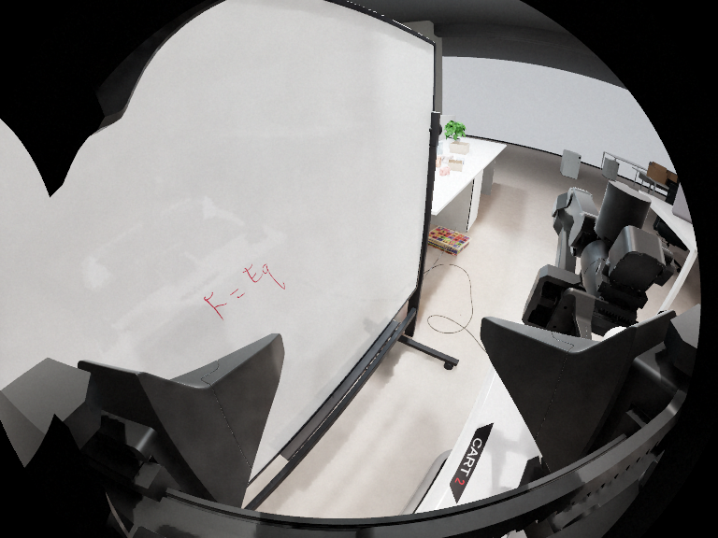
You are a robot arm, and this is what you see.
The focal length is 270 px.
<question>Is pixel x=384, y=333 out past 130 centimetres from the camera?</question>
<answer>no</answer>
<question>Please tell me the depth of pixel x=106, y=179 as seen from the camera.</question>
<answer>15.2 centimetres</answer>
<question>Distance from pixel x=249, y=242 to pixel x=602, y=306?</question>
<answer>40.0 centimetres</answer>
<question>distance from camera to pixel x=602, y=306?</question>
<answer>16.9 centimetres</answer>
